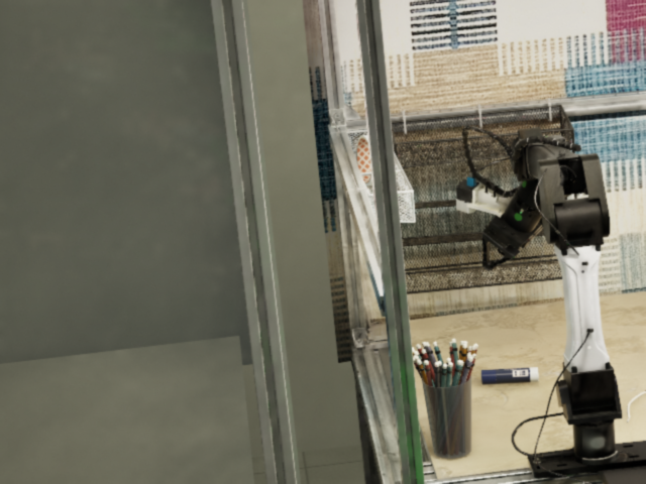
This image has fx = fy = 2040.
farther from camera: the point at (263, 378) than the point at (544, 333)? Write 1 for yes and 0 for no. 0
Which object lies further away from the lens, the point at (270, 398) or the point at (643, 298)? The point at (643, 298).
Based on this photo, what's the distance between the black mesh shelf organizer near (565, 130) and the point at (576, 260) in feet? About 2 feet.
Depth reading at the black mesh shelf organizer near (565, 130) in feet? About 12 feet.
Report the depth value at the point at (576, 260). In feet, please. About 10 feet.
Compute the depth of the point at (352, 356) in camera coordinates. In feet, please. About 12 feet.
